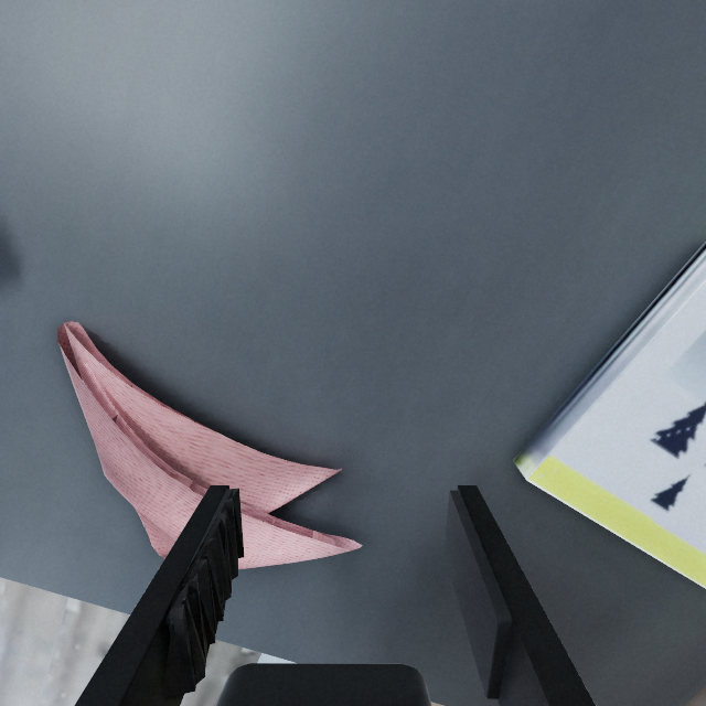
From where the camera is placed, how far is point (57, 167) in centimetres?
17.7

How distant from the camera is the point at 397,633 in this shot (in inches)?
10.74

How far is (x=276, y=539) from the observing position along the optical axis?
210 mm

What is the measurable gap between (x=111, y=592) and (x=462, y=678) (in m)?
0.265

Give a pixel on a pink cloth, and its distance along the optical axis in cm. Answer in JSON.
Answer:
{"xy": [161, 478], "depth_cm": 19.4}

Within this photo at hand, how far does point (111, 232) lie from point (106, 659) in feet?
0.585

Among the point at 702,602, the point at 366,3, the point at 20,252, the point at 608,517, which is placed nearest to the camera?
the point at 366,3

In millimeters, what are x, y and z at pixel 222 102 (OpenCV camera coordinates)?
(-59, -113, 170)

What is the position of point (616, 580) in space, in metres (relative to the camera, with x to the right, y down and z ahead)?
(0.181, 0.156, 0.259)

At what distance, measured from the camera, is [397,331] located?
20.3cm

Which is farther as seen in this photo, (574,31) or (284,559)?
(284,559)

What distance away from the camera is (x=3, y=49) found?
0.163 metres

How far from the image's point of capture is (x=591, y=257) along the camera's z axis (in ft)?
0.631

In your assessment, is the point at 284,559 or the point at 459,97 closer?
the point at 459,97

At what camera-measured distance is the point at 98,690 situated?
0.071m

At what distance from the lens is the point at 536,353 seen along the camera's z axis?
208 millimetres

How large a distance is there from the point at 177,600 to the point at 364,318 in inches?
5.67

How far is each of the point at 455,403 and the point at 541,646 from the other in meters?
0.144
